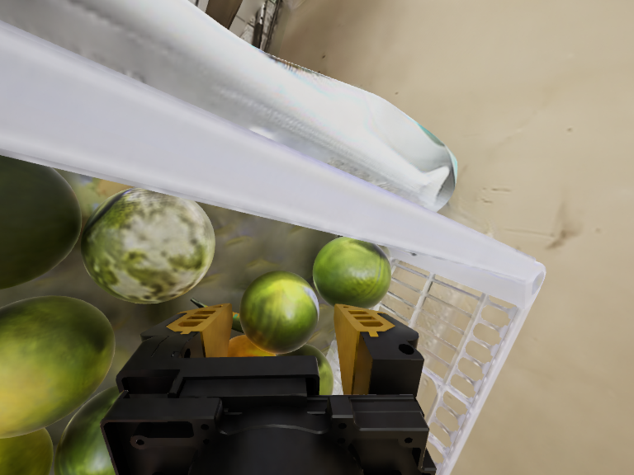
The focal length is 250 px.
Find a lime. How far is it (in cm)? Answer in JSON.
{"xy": [289, 305], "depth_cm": 16.0}
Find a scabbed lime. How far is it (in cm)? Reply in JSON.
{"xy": [158, 265], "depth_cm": 10.6}
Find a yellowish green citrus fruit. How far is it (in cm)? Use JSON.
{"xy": [14, 350], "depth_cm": 9.7}
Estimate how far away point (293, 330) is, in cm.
16.0
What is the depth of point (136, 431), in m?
0.075
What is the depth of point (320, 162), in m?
0.050
